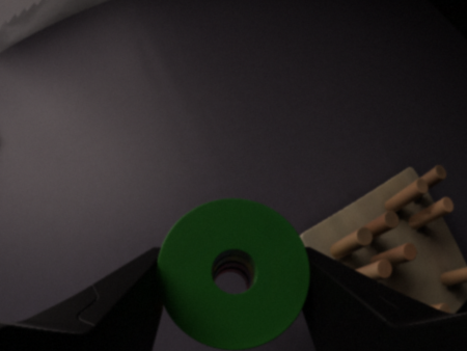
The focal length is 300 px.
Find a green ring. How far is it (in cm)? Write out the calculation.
Pixel: (269, 237)
Endpoints: (156, 274), (310, 274)
Span in the image = 310 - 156 = 154 px
Physical span ≈ 4.4 cm
Depth = focal length * physical span / span in the image = 300 * 4.4 / 154 = 8.6 cm
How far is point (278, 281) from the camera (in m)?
0.08
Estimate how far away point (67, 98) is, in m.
0.22
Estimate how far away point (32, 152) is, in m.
0.21
